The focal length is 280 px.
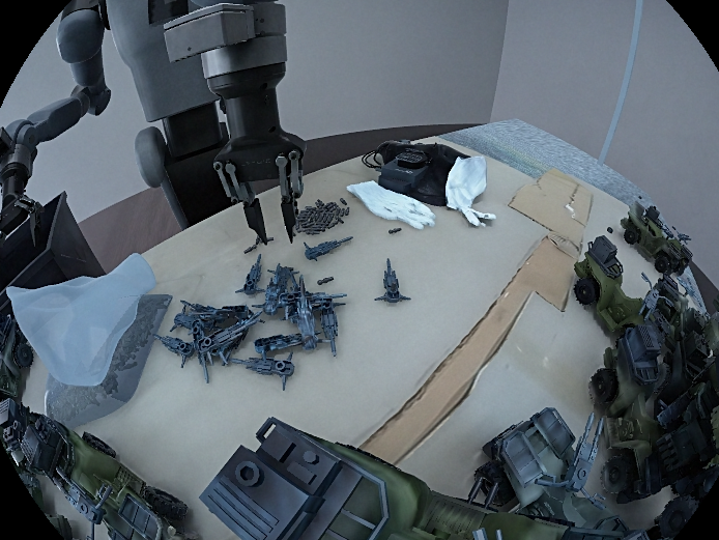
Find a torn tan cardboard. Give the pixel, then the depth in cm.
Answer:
(548,203), 55.7 cm

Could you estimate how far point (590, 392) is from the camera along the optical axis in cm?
23.8

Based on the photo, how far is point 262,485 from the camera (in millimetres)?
75

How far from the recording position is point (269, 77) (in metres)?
0.178

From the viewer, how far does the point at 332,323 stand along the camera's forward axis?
1.041 feet

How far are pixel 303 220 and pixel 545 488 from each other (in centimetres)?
48.9

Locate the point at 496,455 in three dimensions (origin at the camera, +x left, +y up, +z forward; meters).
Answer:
(-0.113, -0.154, 0.175)

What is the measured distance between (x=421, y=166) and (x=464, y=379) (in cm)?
43.3

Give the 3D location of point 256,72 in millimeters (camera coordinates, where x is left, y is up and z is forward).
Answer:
(81, 152, 167)

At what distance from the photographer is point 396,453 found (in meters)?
0.218

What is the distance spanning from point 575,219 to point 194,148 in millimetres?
867

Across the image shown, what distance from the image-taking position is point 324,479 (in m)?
0.086

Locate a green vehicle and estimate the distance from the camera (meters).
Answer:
(630, 433), 0.161 meters

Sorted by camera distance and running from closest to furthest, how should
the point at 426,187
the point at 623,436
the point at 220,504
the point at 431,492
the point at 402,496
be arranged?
the point at 220,504
the point at 402,496
the point at 431,492
the point at 623,436
the point at 426,187

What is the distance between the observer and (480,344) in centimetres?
30.1

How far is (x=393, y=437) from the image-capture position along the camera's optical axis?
0.229 meters

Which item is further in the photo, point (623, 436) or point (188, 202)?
point (188, 202)

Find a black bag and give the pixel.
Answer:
(425, 168)

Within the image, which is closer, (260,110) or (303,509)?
(303,509)

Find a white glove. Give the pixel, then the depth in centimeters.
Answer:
(467, 188), 51.2 centimeters

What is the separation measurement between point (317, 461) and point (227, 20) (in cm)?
22.5
